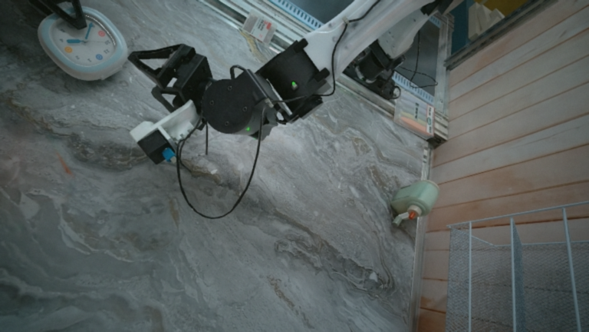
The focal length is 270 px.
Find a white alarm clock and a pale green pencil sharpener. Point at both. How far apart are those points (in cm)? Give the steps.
White alarm clock: pixel (89, 51), depth ~ 41.7 cm
Pale green pencil sharpener: pixel (411, 204), depth ~ 57.9 cm
Difference in the image plane ~ 62.0 cm
Depth difference = 57.9 - 41.7 = 16.2 cm
Distance = sqrt(difference in the image plane**2 + depth difference**2) = sqrt(62.0**2 + 16.2**2) = 64.1 cm
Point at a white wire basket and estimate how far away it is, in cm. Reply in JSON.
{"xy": [520, 308], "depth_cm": 39.8}
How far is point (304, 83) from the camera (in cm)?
34.8
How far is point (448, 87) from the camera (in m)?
0.89
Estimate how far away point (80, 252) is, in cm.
38.1
